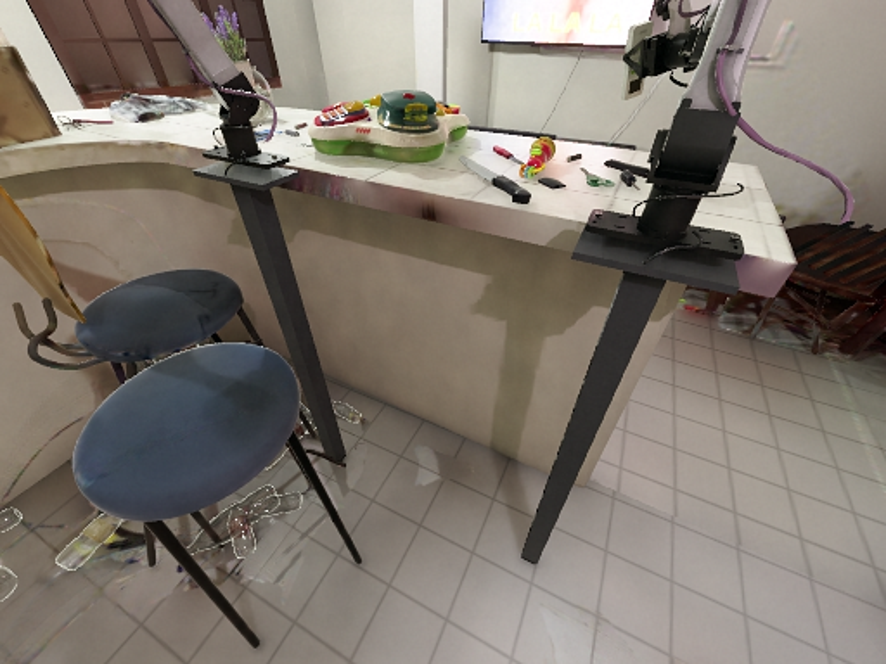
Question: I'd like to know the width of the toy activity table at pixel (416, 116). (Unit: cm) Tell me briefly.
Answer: Maybe 15.9 cm.

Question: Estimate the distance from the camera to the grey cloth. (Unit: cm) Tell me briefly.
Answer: It's about 130.6 cm away.

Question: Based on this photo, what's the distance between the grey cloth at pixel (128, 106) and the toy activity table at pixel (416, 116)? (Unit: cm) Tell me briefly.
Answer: My estimate is 114.5 cm.

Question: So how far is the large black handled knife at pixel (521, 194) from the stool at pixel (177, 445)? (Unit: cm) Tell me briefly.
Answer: ~80.4 cm

